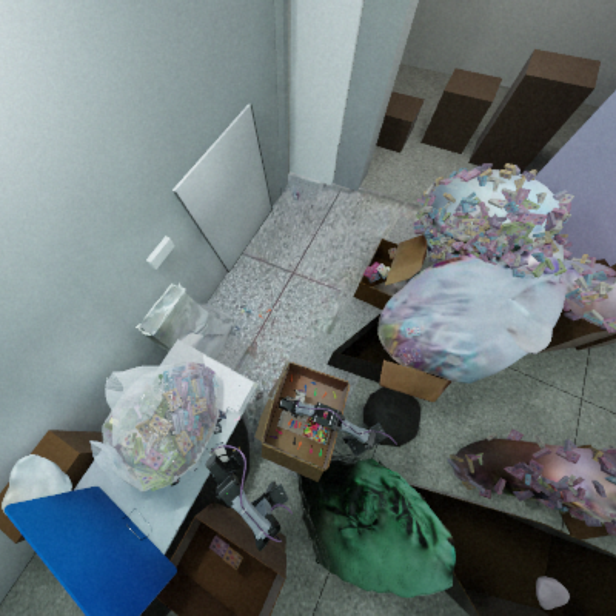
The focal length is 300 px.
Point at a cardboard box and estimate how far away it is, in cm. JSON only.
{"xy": [354, 359], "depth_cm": 206.6}
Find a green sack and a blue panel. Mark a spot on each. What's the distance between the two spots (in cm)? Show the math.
Green sack: pixel (382, 552), depth: about 148.9 cm
Blue panel: pixel (90, 524), depth: about 128.5 cm
Gap in the image plane: about 137.8 cm
Depth gap = 148.9 - 128.5 = 20.4 cm
Straight-line distance = sqrt(gap in the image plane^2 + depth gap^2) = sqrt(137.8^2 + 20.4^2) = 139.3 cm
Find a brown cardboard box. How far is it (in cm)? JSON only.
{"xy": [319, 464], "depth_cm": 172.4}
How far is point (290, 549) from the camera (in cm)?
196.7
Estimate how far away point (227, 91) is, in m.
1.777
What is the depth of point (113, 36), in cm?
110.2
